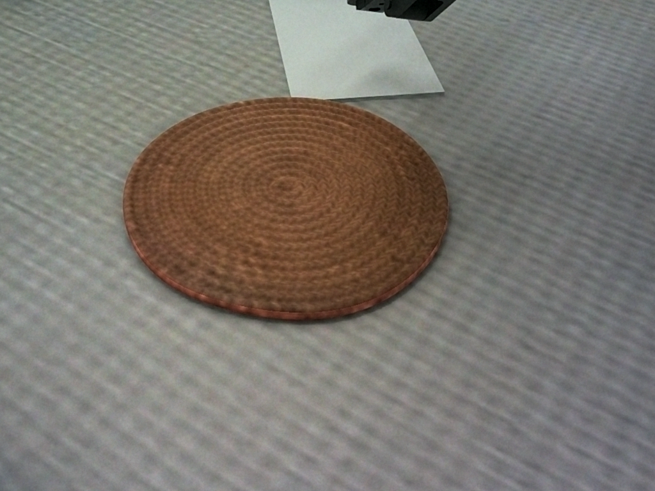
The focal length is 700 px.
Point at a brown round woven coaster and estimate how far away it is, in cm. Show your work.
Location: (268, 217)
Endpoints: (122, 208), (448, 208)
Span in the image = 448 - 122 = 326 px
Real span: about 15.5 cm
Distance = focal length * real span / span in the image = 700 * 15.5 / 326 = 33.3 cm
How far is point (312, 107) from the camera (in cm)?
39.3
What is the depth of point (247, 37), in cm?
45.7
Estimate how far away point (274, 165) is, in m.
0.35
